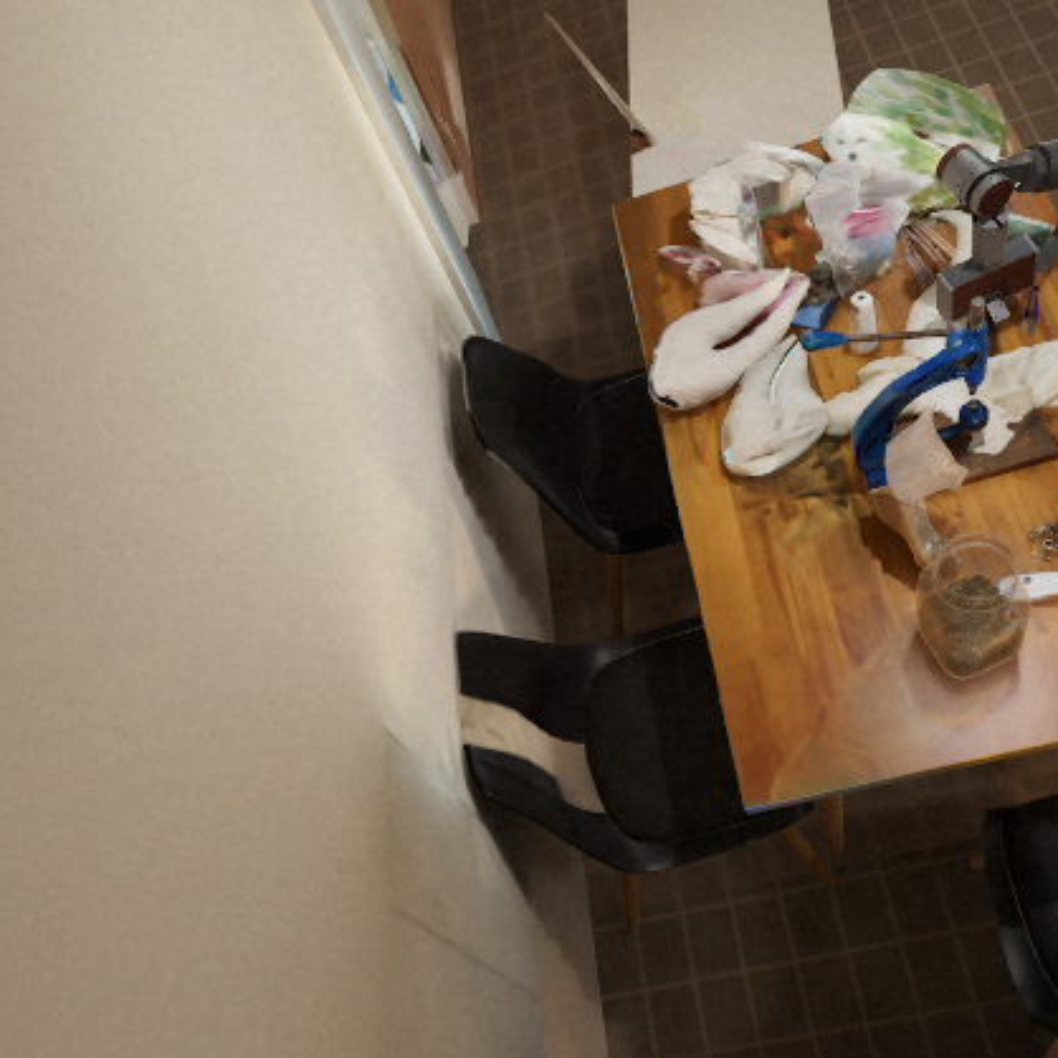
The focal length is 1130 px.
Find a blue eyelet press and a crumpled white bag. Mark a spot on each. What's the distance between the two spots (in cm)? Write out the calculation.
Blue eyelet press: pixel (879, 411), depth ≈ 172.5 cm
Crumpled white bag: pixel (740, 198), depth ≈ 209.4 cm
Gap across the image ≈ 48.0 cm
Depth gap = 209.4 − 172.5 = 36.9 cm
Straight-line distance = √(gap across the image² + depth gap²) = √(48.0² + 36.9²) = 60.5 cm
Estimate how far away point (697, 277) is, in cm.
215.0
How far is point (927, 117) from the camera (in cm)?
208.3
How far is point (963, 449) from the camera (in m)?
1.838
